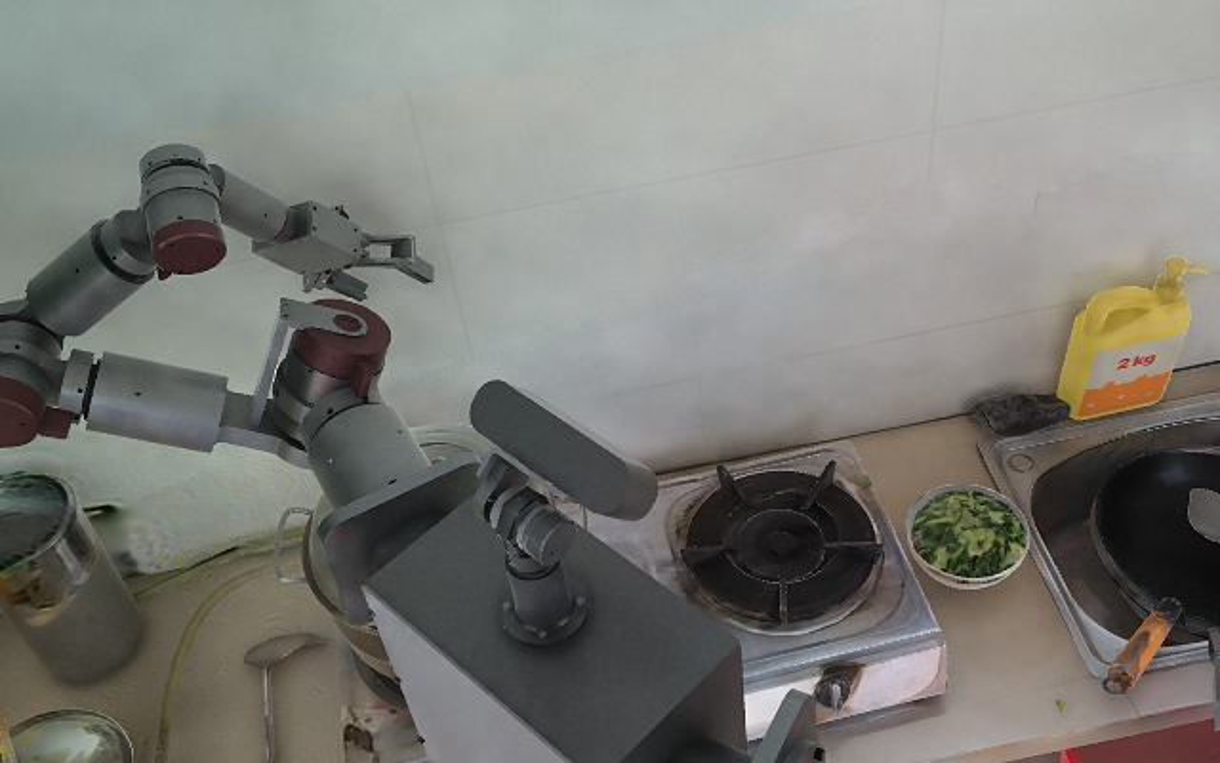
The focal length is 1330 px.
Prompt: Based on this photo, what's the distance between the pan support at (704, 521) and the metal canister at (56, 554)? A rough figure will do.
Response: 80 cm

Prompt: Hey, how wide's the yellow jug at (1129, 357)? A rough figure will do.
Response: 16 cm

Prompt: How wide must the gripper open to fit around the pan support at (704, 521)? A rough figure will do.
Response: 24 cm

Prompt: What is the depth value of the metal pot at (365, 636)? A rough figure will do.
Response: 148 cm

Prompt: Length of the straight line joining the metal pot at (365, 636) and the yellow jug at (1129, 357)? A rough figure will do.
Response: 109 cm

